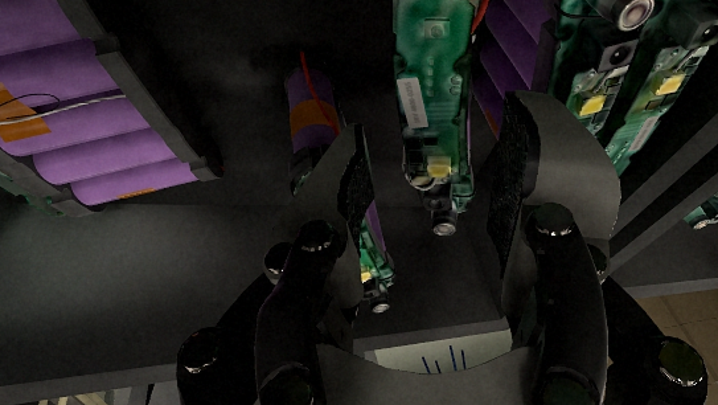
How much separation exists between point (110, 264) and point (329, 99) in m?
0.16

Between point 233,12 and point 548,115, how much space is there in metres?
0.15

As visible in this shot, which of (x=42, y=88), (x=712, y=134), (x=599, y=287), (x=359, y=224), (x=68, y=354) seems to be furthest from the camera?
(x=68, y=354)

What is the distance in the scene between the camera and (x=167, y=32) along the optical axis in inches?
7.36

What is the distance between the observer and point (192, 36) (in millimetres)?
190

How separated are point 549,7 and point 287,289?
0.12 m

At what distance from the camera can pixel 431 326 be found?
0.26 m

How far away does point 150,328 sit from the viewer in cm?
22.9

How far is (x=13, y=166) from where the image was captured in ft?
0.66

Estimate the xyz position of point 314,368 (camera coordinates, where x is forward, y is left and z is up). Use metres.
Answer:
(0.068, 0.007, -0.027)

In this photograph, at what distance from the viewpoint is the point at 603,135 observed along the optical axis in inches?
6.26

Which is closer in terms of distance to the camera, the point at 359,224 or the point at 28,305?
the point at 359,224

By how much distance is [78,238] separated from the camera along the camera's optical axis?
25.1 cm

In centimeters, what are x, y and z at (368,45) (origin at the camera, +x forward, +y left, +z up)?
(20.4, -0.6, 8.0)

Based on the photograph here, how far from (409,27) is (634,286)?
28.9cm

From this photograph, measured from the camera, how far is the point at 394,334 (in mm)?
254

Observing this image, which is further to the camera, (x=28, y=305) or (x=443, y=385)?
(x=28, y=305)

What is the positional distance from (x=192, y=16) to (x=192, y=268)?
14.2 cm

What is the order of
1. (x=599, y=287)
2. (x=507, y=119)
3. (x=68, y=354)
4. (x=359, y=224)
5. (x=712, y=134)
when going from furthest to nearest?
(x=68, y=354), (x=712, y=134), (x=359, y=224), (x=507, y=119), (x=599, y=287)

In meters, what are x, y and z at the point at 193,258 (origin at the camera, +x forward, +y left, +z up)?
(0.258, 0.097, -0.034)

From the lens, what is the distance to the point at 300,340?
70 millimetres

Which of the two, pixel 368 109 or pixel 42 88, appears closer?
pixel 42 88
